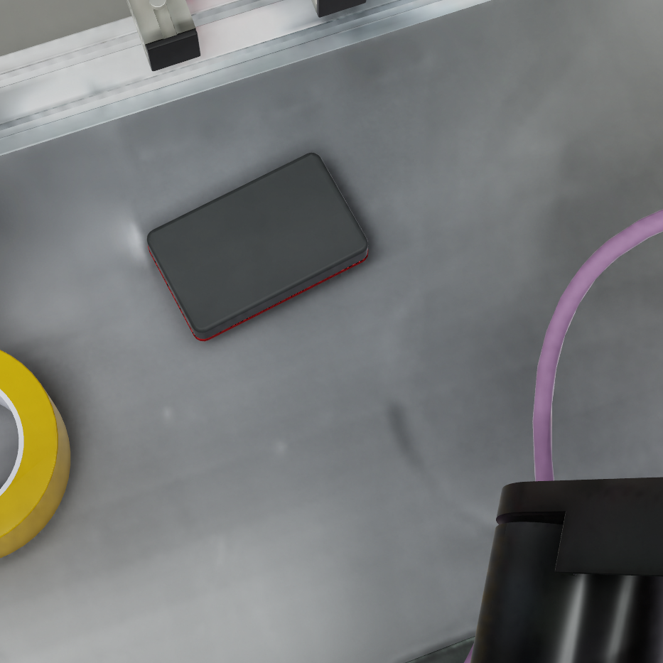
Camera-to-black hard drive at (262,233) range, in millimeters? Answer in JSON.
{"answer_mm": 923}
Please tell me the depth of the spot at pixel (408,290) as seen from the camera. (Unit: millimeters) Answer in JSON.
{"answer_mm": 939}
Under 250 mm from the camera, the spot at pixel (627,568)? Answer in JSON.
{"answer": false}
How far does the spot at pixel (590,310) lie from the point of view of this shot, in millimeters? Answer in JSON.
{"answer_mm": 937}
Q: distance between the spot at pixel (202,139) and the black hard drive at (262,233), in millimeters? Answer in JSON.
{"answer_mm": 76}
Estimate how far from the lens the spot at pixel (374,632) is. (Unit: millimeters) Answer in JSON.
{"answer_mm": 889}
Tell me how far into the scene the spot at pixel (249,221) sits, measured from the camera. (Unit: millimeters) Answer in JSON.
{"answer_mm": 925}
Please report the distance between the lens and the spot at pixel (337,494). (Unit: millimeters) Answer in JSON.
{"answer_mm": 908}
